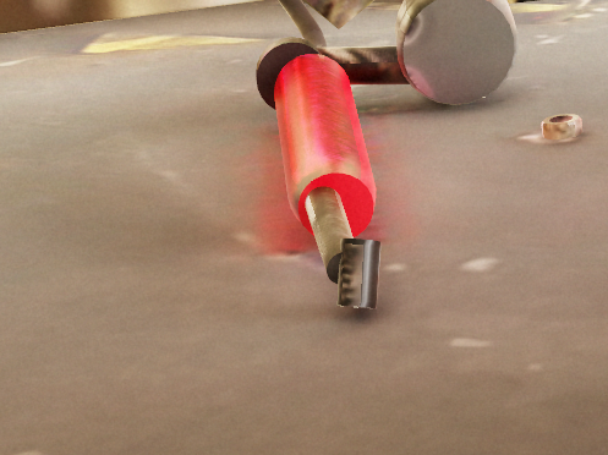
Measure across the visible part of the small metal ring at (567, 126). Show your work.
Physical size ≈ 1.5 cm
Opposite edges: (541, 126), (582, 126)
Apparent size = 582 - 541 = 41 px
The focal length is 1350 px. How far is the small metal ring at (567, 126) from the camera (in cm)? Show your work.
Distance from the camera = focal length · physical size / apparent size = 1350 · 1.5 / 41 = 49.4 cm
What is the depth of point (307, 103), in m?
0.491
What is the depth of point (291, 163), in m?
0.443
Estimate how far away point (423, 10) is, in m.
0.550
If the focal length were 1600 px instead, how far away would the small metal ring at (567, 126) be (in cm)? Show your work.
Distance from the camera = focal length · physical size / apparent size = 1600 · 1.5 / 41 = 58.5 cm
